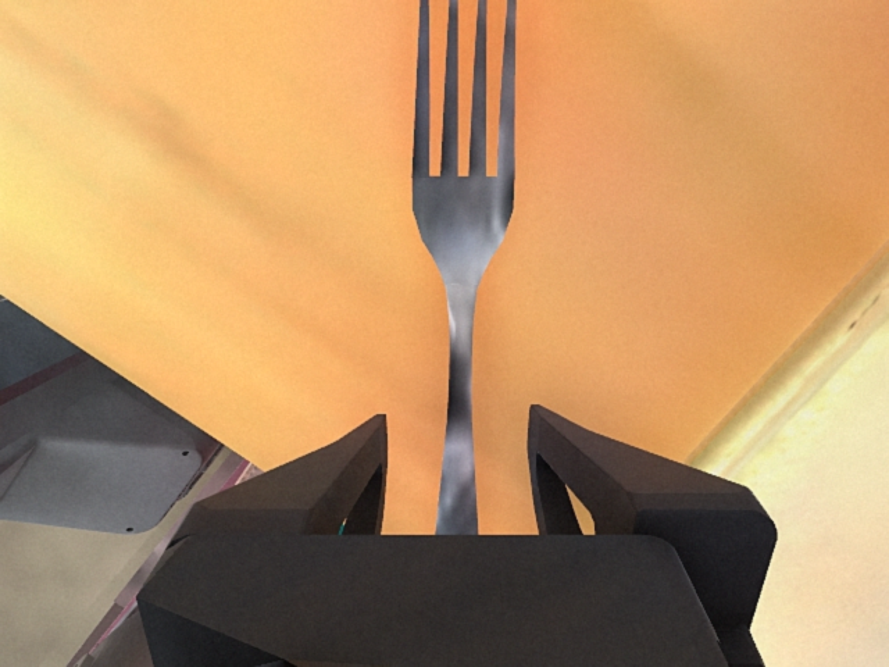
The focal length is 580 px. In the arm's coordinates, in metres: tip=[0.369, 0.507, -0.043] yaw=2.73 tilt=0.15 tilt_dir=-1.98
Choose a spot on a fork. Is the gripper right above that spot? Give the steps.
Fork: at (464, 221)
Spot straight below the gripper: (456, 418)
Offset right in the image ~ 0.002 m
Offset up in the image ~ 0.055 m
Image right, in the arm's axes = (cos(yaw), sin(yaw)) = (cos(2.73), sin(2.73)) = (-0.916, 0.400)
Image up, in the arm's axes = (-sin(yaw), cos(yaw)) = (-0.400, -0.916)
Move = offset right * image right + offset up * image up = 0.002 * (-0.916, 0.400) + 0.055 * (-0.400, -0.916) = (-0.024, -0.050) m
New position = tip + move = (0.369, 0.507) + (-0.024, -0.050) = (0.345, 0.457) m
Length of the move = sqrt((-0.024)**2 + (-0.050)**2) = 0.055 m
Lined up (within 0.02 m)? 0.055 >= 0.02, so no
